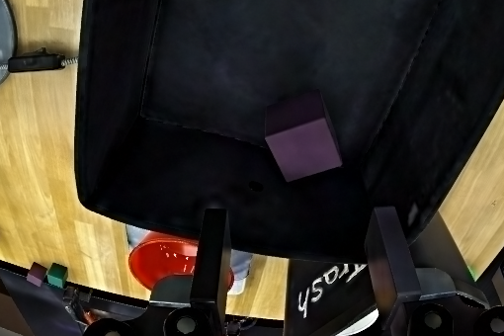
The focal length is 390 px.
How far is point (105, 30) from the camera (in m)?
0.111
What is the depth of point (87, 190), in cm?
13.1
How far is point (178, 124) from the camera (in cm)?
18.7
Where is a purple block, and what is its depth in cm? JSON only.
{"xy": [304, 126], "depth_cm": 15.0}
